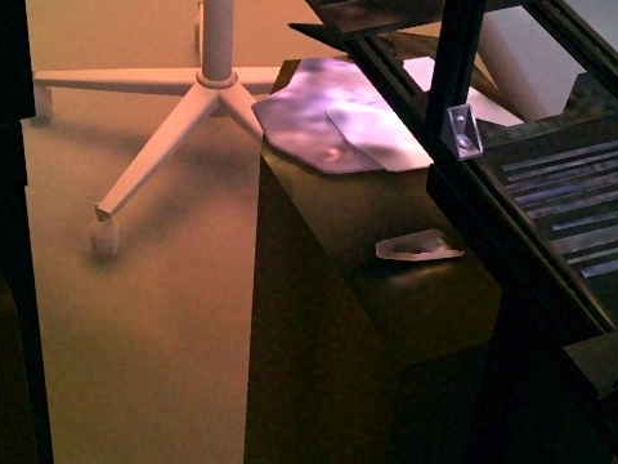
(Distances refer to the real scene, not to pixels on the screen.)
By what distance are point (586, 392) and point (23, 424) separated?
1.736 feet

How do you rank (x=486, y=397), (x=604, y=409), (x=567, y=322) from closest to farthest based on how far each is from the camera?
1. (x=604, y=409)
2. (x=567, y=322)
3. (x=486, y=397)

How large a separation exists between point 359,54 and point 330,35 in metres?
0.222

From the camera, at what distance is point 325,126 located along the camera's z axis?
118.0cm

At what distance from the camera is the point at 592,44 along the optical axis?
1.019 meters

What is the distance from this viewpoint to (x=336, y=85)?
4.028 feet

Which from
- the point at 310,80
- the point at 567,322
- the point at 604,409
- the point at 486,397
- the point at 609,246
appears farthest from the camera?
the point at 310,80

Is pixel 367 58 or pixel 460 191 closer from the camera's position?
pixel 460 191

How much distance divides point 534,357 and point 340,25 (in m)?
0.302

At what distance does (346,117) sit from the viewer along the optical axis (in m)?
1.183

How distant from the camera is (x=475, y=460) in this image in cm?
103.0

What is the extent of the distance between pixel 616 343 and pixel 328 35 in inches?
22.38

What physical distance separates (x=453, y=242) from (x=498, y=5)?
200 millimetres

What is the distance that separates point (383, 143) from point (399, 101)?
20.8 cm

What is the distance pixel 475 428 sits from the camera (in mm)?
1016

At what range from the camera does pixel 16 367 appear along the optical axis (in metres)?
1.019

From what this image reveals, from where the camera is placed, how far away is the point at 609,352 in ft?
2.423

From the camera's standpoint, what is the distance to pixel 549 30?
1.061 meters

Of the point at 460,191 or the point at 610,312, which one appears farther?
the point at 460,191

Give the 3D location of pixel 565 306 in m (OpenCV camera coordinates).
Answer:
(0.162, 0.047, 0.803)

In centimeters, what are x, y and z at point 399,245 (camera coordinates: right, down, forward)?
(7.6, 1.1, 106.0)

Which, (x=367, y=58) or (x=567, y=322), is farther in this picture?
(x=367, y=58)

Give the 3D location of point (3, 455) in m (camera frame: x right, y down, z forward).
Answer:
(-0.262, 0.191, 1.081)
